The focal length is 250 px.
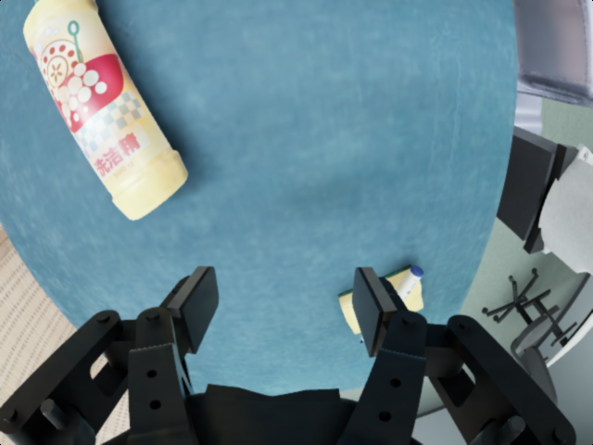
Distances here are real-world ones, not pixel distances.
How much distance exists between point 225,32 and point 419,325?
0.661ft

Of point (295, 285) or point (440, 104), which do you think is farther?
point (295, 285)

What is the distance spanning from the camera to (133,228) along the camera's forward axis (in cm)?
21.9

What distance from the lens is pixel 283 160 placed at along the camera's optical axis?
19.7 cm

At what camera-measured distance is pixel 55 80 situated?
3.55 inches

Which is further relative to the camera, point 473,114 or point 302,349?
point 302,349

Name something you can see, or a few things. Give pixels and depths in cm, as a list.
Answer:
- yellow bottle [144, 171]: 13.8 cm

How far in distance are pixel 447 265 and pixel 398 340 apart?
0.271m

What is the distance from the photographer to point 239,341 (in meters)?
0.326

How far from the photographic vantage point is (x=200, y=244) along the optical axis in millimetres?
234

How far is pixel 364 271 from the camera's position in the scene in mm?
105

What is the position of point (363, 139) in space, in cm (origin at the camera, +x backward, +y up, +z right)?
(-19.2, 6.6, 5.4)

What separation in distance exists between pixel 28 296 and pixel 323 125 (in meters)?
0.765

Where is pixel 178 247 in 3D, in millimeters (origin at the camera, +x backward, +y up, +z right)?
(-234, -24, -117)

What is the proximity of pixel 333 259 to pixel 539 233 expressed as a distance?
0.318 metres

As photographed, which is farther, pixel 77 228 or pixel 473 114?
pixel 77 228

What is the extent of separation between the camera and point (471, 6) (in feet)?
0.412

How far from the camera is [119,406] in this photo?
0.439 meters
